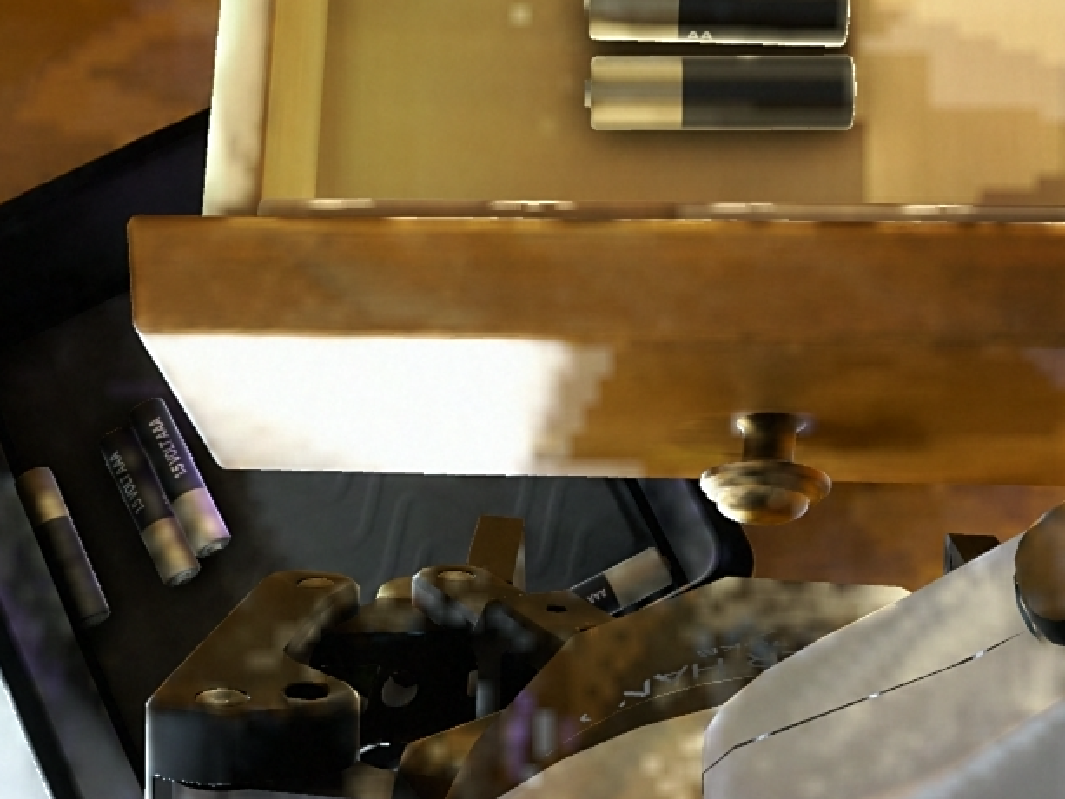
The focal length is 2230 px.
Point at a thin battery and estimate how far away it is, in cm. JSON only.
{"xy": [75, 565], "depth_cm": 56.6}
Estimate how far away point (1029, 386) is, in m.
0.355
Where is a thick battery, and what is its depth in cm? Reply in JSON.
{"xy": [657, 79], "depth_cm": 41.6}
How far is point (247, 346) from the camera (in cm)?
35.6
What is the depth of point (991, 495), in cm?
56.9
